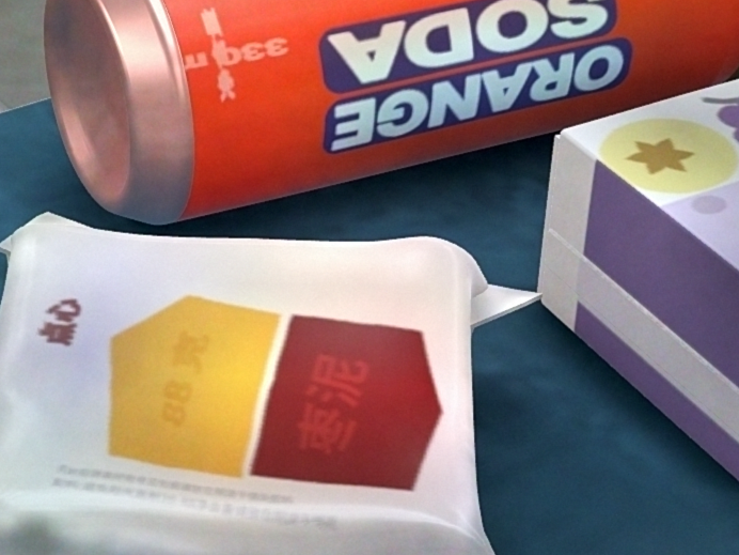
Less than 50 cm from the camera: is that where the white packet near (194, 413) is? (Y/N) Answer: Y
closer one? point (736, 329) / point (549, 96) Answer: point (736, 329)
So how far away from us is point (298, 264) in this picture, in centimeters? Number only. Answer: 36.7
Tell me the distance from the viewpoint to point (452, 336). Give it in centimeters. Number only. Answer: 35.3
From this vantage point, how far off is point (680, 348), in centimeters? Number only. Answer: 37.3
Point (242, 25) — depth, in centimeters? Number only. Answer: 39.9
